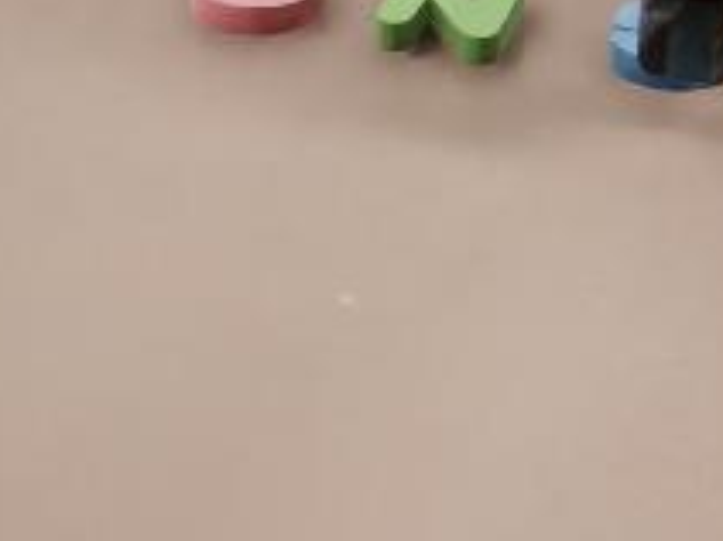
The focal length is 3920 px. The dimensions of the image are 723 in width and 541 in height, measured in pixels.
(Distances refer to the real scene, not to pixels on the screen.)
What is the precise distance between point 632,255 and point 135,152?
117 millimetres

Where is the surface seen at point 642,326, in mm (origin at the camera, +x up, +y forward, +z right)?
(-12, 828, 59)

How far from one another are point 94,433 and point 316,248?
83mm

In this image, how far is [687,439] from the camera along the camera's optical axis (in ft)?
2.604

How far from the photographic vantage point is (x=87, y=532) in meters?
0.766

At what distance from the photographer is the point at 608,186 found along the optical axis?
2.872ft

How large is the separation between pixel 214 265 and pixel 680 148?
0.116 m

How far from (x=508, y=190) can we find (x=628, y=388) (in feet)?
0.264

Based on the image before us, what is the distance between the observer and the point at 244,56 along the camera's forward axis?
36.29 inches

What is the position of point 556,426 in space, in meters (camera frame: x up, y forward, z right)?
(-0.032, 0.797, 0.040)

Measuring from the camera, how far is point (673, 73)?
34.80 inches

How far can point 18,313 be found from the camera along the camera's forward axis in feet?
2.722

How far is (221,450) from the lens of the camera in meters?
0.789

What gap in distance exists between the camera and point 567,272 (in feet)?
2.774

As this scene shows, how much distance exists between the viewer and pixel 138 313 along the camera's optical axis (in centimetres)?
83.0

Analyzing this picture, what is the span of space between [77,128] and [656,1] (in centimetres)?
13.5

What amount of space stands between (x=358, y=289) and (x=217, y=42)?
0.362ft

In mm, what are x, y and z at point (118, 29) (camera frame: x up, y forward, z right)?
(57, 932, -58)
